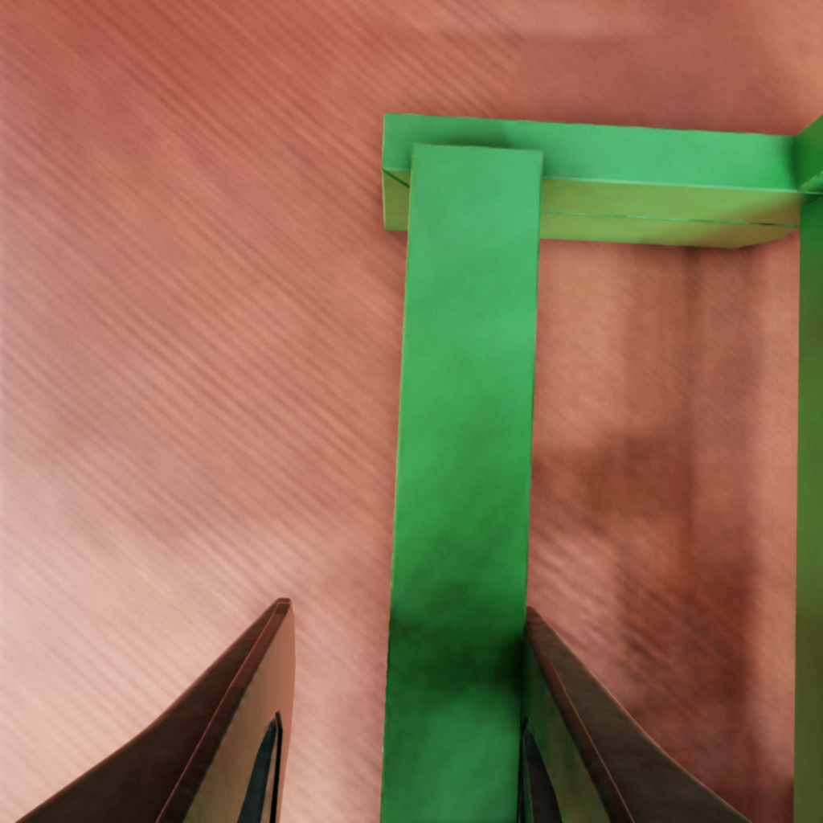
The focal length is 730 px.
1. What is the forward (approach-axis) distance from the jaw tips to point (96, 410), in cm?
3.6 cm.
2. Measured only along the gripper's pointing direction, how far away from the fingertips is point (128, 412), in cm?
3.6 cm.
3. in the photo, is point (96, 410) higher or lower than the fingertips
Higher.
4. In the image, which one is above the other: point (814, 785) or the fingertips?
The fingertips.
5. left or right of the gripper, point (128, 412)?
Left.
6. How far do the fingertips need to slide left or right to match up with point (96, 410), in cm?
Left 5.1 cm.
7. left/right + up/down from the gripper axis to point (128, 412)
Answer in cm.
Left 4.6 cm / up 1.6 cm.
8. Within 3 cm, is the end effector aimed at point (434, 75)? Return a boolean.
False
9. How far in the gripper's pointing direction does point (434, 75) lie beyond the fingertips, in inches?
2.6 in.
